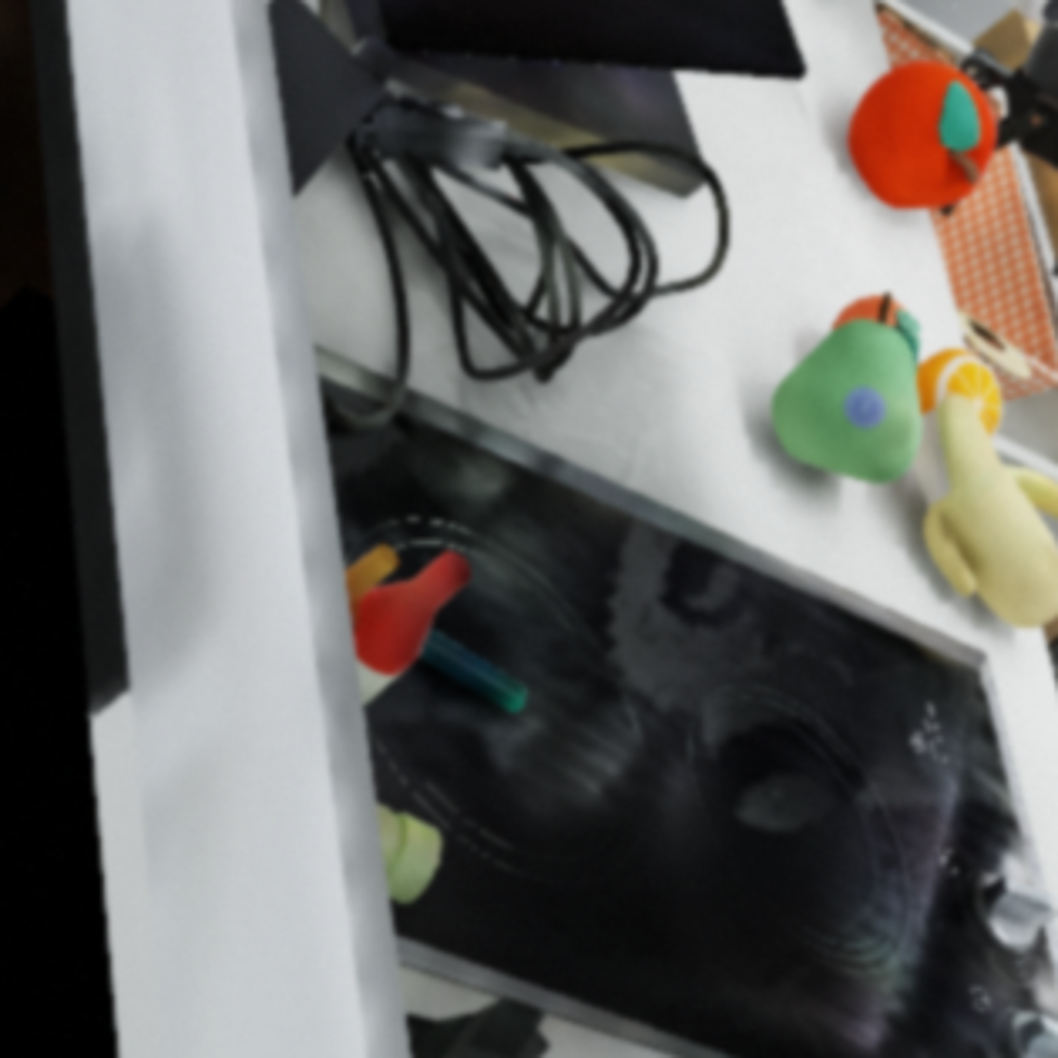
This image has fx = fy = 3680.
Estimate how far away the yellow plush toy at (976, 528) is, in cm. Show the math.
Physical size: about 7.2 cm
Endpoints: (940, 569), (1030, 470)
Size in pixels = sqrt((1030 - 940)^2 + (569 - 470)^2) = 134 px
Distance = focal length * physical size / size in pixels = 3680 * 7.2 / 134 = 197.7 cm
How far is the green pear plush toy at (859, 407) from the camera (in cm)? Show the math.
Physical size: about 8.2 cm
Endpoints: (792, 456), (920, 365)
Size in pixels = sqrt((920 - 792)^2 + (456 - 365)^2) = 157 px
Distance = focal length * physical size / size in pixels = 3680 * 8.2 / 157 = 192.2 cm
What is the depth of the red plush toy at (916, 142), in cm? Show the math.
Physical size: about 8.4 cm
Endpoints: (870, 189), (975, 84)
Size in pixels = sqrt((975 - 870)^2 + (189 - 84)^2) = 148 px
Distance = focal length * physical size / size in pixels = 3680 * 8.4 / 148 = 208.9 cm
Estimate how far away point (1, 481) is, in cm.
168.9
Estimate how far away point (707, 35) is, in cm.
185.1
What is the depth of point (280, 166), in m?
1.481
